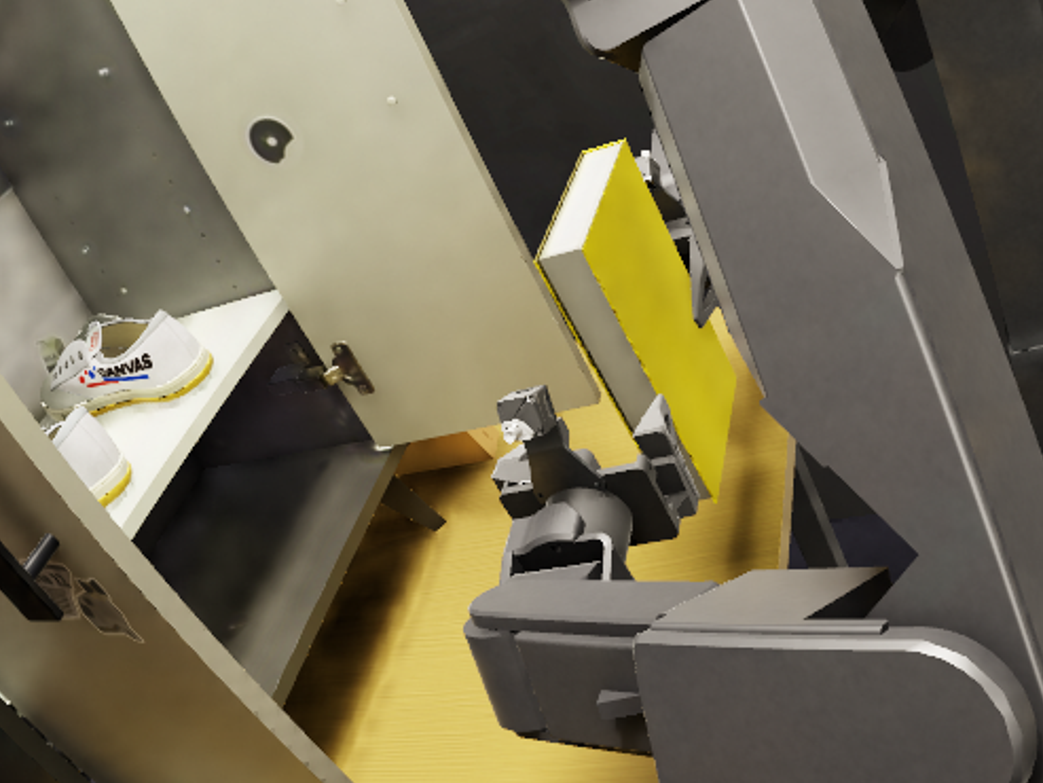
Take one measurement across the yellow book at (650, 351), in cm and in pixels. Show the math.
Real span ≈ 28.1 cm
Opposite edges: (569, 177), (717, 495)
Apparent span = √((717 − 569)² + (495 − 177)²) = 351 px
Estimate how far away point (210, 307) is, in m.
1.044
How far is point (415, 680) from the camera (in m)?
0.974
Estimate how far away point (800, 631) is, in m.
0.392
